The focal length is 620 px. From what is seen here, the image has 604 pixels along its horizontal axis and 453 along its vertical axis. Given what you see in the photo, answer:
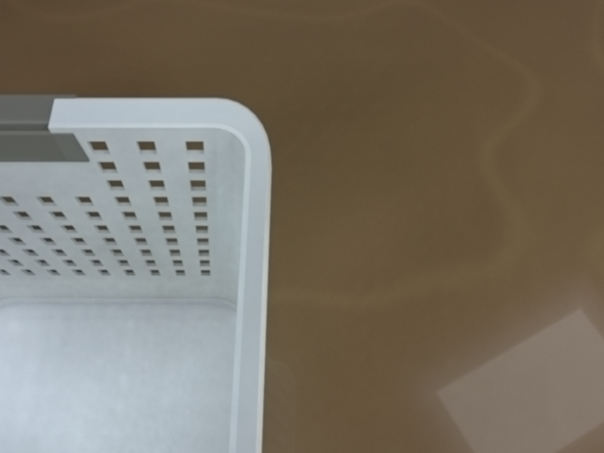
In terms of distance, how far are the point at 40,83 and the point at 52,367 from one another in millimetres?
270

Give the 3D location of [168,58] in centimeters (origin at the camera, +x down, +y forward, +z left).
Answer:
(-15.7, 58.8, 12.5)

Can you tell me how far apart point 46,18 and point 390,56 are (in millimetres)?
335

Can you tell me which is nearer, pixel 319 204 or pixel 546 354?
pixel 546 354

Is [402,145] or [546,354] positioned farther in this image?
[402,145]

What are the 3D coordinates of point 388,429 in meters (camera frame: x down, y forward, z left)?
(0.143, 0.440, -0.061)

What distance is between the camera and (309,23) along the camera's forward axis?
1.984 ft

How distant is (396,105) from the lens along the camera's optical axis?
0.561m

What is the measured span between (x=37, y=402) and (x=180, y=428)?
106 millimetres

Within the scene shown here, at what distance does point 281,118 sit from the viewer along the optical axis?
557mm

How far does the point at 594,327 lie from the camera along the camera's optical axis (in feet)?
1.540

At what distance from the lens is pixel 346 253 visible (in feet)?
1.636

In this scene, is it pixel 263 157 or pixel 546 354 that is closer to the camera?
pixel 263 157

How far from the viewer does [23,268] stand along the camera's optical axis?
1.362 feet

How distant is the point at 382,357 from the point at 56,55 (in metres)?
0.410

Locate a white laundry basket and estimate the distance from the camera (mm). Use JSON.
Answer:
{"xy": [72, 355], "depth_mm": 462}

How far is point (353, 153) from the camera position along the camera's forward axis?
54.0 centimetres

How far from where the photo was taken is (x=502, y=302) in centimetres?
47.9
